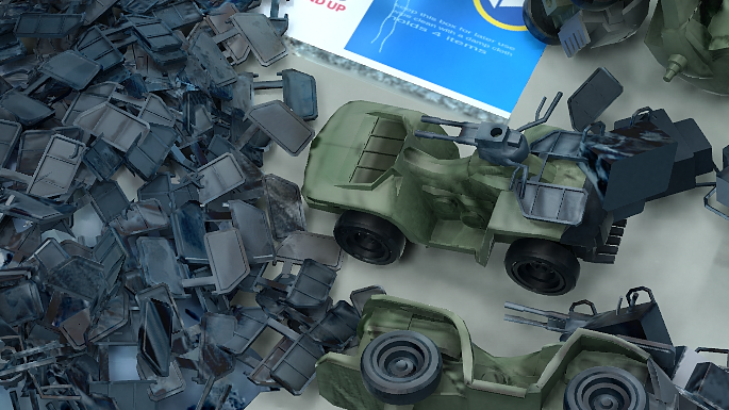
The distance from the camera to point (672, 20) comes out to 37.6 in.
Going straight from point (587, 98) to point (382, 135) covers 6.0 in.
The estimated depth of point (382, 135) from the camera is 35.9 in.
Relative to point (719, 370), point (587, 98) is further back by 5.9 in.
Along the camera's viewing axis, point (44, 131) is 35.6 in out.
